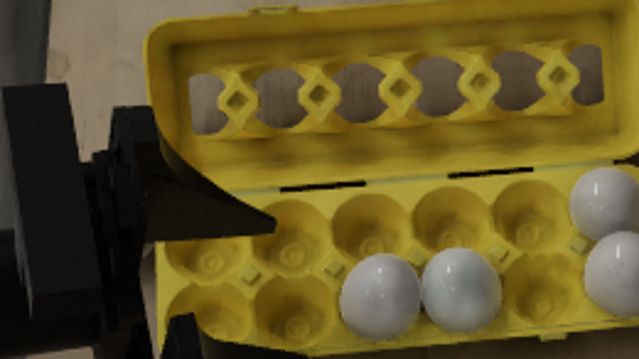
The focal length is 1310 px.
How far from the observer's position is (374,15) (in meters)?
0.779

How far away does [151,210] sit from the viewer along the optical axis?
0.643m

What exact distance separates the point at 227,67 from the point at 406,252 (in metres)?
0.156

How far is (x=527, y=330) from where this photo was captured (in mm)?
722

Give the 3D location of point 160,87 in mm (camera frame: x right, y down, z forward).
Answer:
(-92, -54, 784)

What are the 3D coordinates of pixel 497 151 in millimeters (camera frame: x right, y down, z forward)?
(108, -17, 792)

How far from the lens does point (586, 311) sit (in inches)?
28.56

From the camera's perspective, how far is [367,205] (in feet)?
2.545

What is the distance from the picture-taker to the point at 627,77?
0.785 meters

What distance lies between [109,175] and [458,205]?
0.856 feet

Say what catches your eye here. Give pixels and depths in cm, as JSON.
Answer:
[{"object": "white egg", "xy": [392, 293], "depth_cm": 70.5}]

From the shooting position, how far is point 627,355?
2.452ft

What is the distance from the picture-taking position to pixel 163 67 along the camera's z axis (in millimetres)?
790

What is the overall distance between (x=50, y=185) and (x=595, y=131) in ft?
1.306
